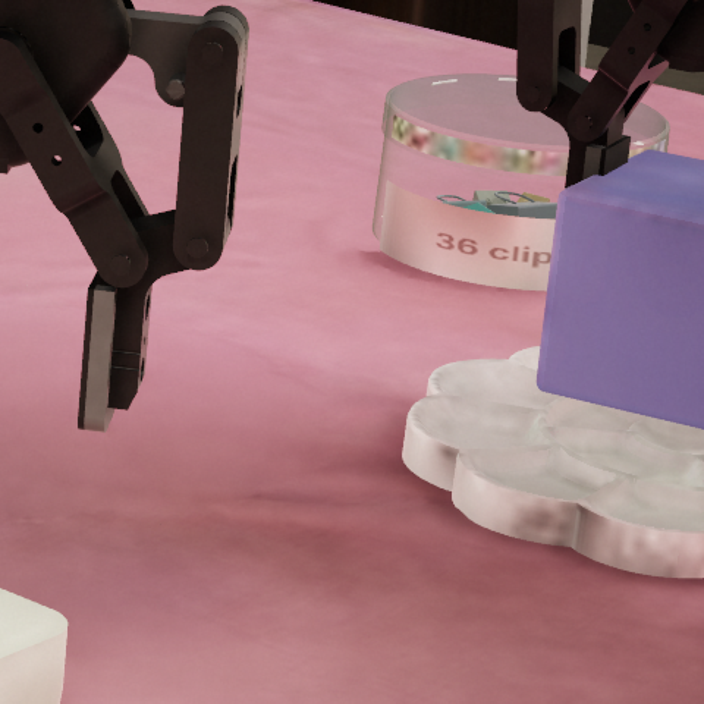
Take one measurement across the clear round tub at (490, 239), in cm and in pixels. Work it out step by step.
Actual span ≈ 4.3 cm
Edges: (449, 278), (476, 171)
Apparent span = √((476 - 449)² + (278 - 171)²) = 110 px
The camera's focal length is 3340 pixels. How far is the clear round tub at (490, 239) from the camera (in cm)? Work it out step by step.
Depth = focal length × actual span / apparent span = 3340 × 4.3 / 110 = 130.6 cm
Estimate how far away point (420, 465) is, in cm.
104.8
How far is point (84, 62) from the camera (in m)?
0.78
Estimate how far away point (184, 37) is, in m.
0.79
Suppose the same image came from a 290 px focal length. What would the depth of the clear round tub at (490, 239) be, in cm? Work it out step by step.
Depth = focal length × actual span / apparent span = 290 × 4.3 / 110 = 11.3 cm
